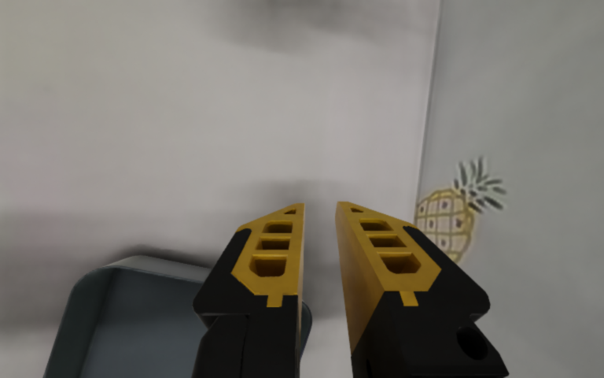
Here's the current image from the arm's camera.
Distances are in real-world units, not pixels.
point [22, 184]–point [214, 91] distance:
0.164 m
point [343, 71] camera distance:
0.240 m
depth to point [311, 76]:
0.231 m
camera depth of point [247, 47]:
0.213 m
